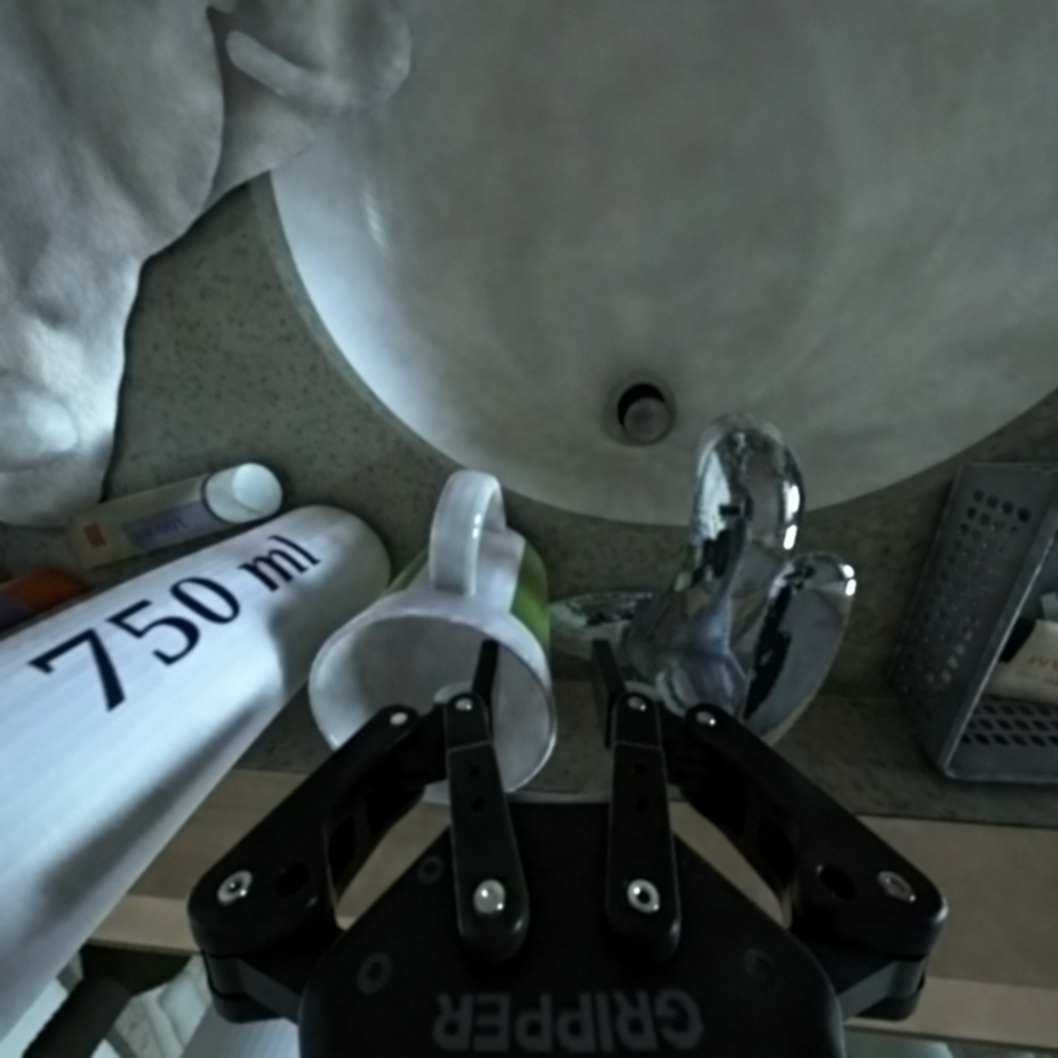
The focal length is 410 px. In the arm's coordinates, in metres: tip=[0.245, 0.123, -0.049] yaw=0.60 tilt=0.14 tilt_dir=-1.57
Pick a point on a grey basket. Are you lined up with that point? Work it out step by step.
Grey basket: pixel (959, 557)
Where the gripper would land: (547, 610)
Error right in the picture: about 0.201 m
Error up in the picture: about 0.026 m
Picture right, in the arm's axes = (cos(yaw), sin(yaw)) = (cos(0.60), sin(0.60)) = (0.825, 0.565)
Picture up, in the arm's axes = (-sin(yaw), cos(yaw)) = (-0.565, 0.825)
Move = error right * picture right + error up * picture up = 0.201 * (0.825, 0.565) + 0.026 * (-0.565, 0.825) = (0.151, 0.135) m
New position = tip + move = (0.245, 0.123) + (0.151, 0.135) = (0.396, 0.258) m
Distance to move = sqrt(0.151^2 + 0.135^2) = 0.203 m
Lined up (within 0.02 m)? 0.203 >= 0.02, so no
